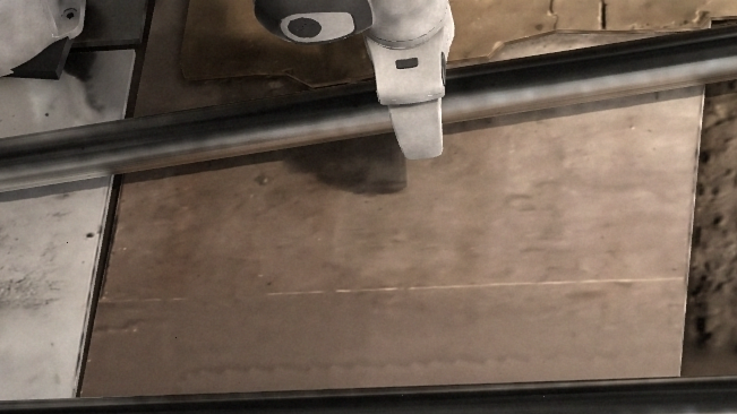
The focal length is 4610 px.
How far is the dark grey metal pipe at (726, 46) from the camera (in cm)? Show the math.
Actual size ≈ 5.3 cm
Edge pixels: (723, 26), (731, 80)
Apparent size = √((731 - 723)² + (80 - 26)²) = 55 px
Distance = focal length · actual size / apparent size = 4610 · 5.3 / 55 = 444.2 cm
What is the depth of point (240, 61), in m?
4.658
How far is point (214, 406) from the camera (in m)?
4.354
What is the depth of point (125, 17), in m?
4.736
